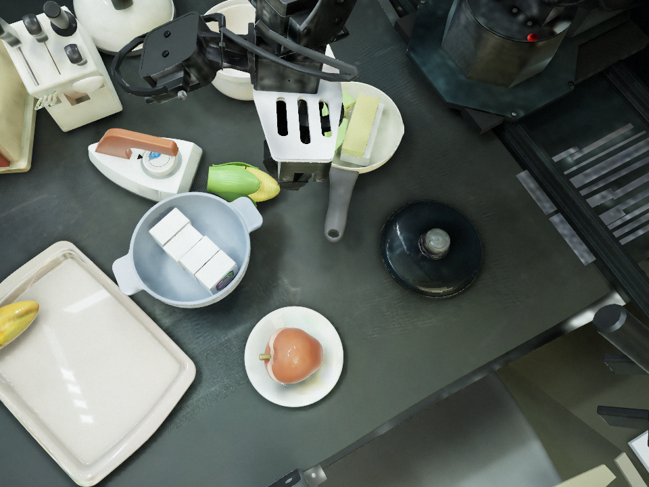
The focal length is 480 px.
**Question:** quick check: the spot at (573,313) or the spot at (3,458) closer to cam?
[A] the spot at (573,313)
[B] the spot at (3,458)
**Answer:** B

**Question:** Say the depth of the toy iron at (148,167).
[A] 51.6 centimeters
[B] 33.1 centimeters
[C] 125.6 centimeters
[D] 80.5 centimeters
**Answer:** A

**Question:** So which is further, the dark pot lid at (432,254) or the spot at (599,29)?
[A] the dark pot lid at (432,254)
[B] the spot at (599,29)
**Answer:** B

